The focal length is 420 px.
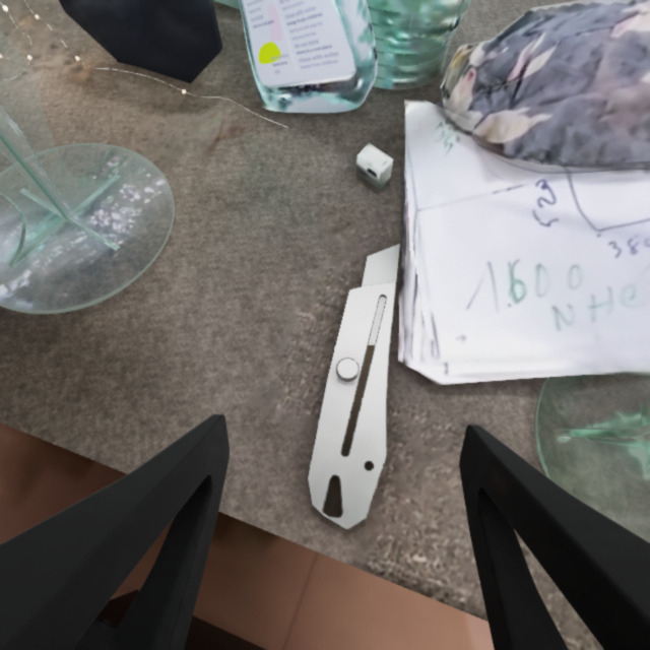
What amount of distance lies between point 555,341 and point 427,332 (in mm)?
71

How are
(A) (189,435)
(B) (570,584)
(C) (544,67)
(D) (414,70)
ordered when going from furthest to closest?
(D) (414,70)
(C) (544,67)
(A) (189,435)
(B) (570,584)

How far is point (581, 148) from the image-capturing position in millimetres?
236

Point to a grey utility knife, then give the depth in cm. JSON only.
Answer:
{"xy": [363, 361], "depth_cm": 25.3}

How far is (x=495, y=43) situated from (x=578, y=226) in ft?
0.491

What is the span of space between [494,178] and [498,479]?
23.1 cm

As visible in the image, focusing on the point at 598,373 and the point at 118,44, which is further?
the point at 118,44

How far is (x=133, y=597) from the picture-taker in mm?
807

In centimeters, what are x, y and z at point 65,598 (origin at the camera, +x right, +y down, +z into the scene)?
(-3.0, 3.2, 4.9)

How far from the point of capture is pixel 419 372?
249 mm

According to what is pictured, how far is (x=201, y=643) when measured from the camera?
2.379ft

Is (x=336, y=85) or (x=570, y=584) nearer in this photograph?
(x=570, y=584)

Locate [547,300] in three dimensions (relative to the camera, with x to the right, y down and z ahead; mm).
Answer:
(129, -14, 243)

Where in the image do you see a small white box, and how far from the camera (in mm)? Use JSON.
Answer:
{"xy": [379, 161], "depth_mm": 305}

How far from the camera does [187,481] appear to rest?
82 mm

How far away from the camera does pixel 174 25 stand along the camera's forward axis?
0.330m

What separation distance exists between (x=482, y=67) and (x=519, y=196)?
0.102m

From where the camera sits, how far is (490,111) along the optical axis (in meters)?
0.273

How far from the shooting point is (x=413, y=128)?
306 millimetres
